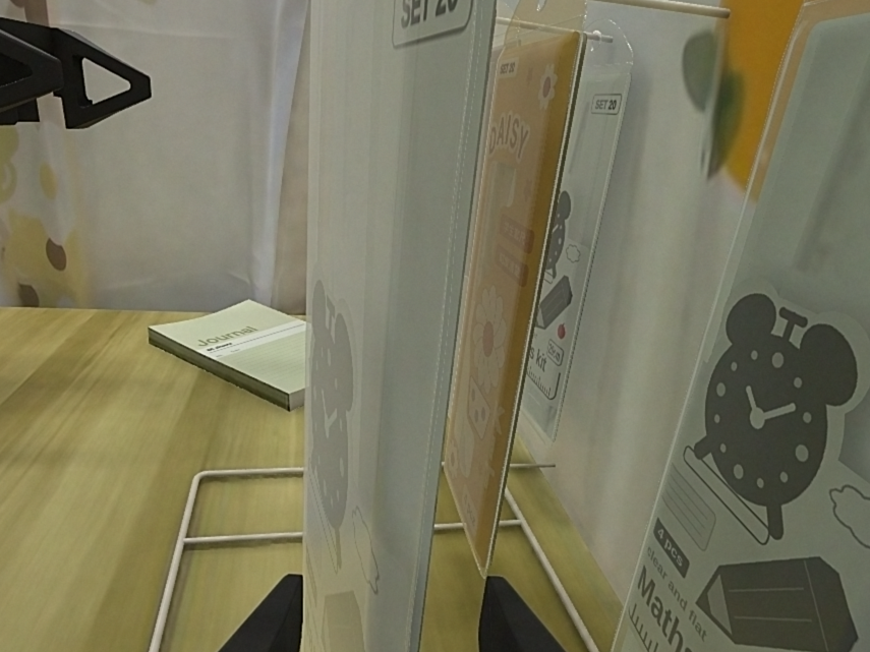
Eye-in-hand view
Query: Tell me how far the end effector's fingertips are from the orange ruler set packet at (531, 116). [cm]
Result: 17.0
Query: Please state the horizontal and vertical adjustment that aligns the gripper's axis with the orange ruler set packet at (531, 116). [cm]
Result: 4.6 right and 8.1 up
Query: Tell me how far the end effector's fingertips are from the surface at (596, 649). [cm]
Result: 22.6
